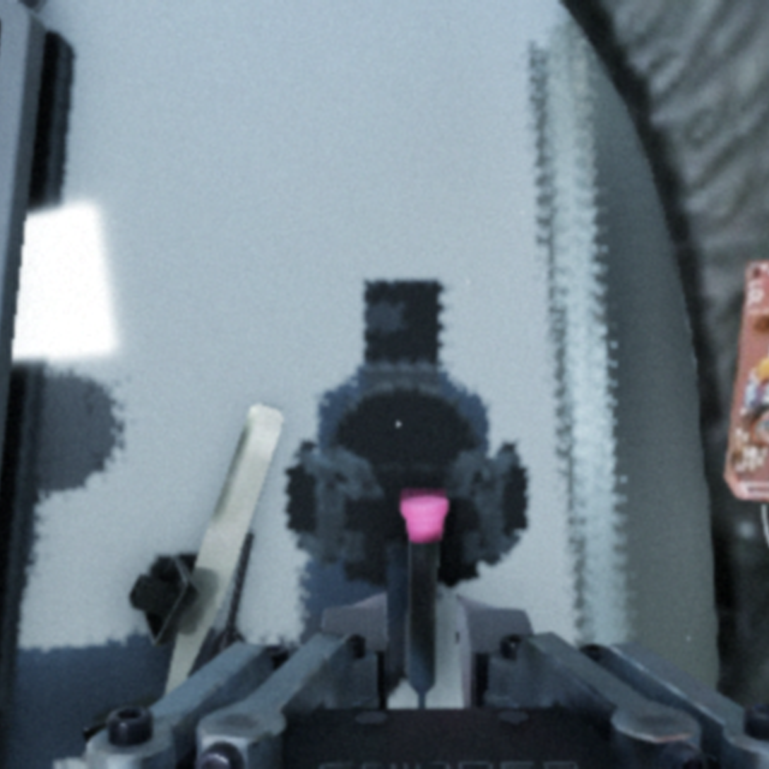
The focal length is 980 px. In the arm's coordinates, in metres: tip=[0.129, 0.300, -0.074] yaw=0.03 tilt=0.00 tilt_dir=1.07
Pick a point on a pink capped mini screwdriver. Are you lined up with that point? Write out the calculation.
Pink capped mini screwdriver: at (421, 681)
Spot straight below the gripper: (419, 598)
Error right in the picture ~ 0.000 m
Error up in the picture ~ -0.021 m
Picture right, in the arm's axes = (cos(yaw), sin(yaw)) = (cos(0.03), sin(0.03)) = (1.000, 0.030)
Picture up, in the arm's axes = (-sin(yaw), cos(yaw)) = (-0.030, 1.000)
Move = error right * picture right + error up * picture up = 0.000 * (1.000, 0.030) + (-0.021) * (-0.030, 1.000) = (0.001, -0.021) m
Target = tip + move = (0.129, 0.300) + (0.001, -0.021) = (0.130, 0.279) m
Distance to move = sqrt(0.001**2 + (-0.021)**2) = 0.021 m
Lined up (within 0.02 m)? 0.021 >= 0.02, so no
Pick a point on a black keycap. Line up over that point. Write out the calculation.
Black keycap: at (159, 618)
Spot straight below the gripper: (419, 598)
Error right in the picture ~ -0.064 m
Error up in the picture ~ -0.006 m
Picture right, in the arm's axes = (cos(yaw), sin(yaw)) = (cos(0.03), sin(0.03)) = (1.000, 0.030)
Picture up, in the arm's axes = (-sin(yaw), cos(yaw)) = (-0.030, 1.000)
Move = error right * picture right + error up * picture up = -0.064 * (1.000, 0.030) + (-0.006) * (-0.030, 1.000) = (-0.064, -0.008) m
Target = tip + move = (0.129, 0.300) + (-0.064, -0.008) = (0.065, 0.292) m
Distance to move = sqrt((-0.064)**2 + (-0.008)**2) = 0.064 m
Lined up to begin with (within 0.02 m)? 0.064 >= 0.02, so no
